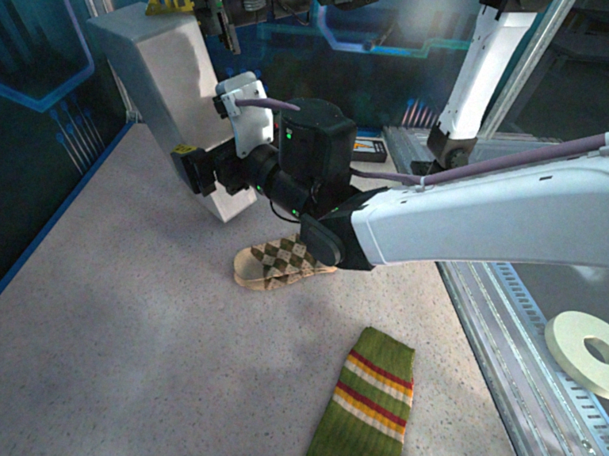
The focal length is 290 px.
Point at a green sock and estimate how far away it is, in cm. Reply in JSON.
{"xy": [367, 395], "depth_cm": 36.3}
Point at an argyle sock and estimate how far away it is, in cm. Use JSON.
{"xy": [281, 279], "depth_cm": 47.9}
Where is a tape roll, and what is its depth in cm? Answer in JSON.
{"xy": [590, 328], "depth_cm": 44.3}
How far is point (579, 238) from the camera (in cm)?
14.2
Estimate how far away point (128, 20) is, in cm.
35.2
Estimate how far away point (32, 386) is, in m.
0.351
